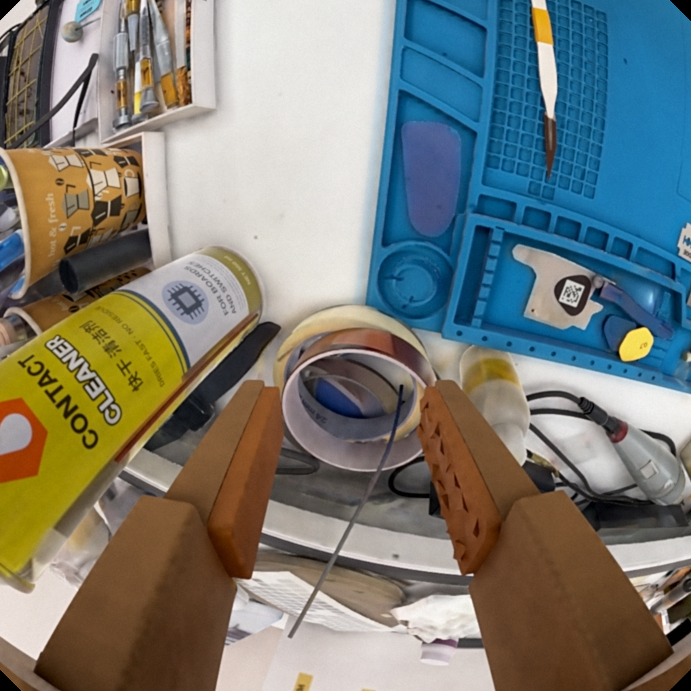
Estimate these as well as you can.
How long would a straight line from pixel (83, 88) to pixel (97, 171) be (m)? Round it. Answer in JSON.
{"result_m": 0.11}
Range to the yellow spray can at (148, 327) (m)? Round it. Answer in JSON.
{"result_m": 0.12}
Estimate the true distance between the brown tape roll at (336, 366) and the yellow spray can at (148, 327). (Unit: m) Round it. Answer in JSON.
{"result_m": 0.12}
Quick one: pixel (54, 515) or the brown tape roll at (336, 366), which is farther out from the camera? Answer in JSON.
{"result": "brown tape roll at (336, 366)"}
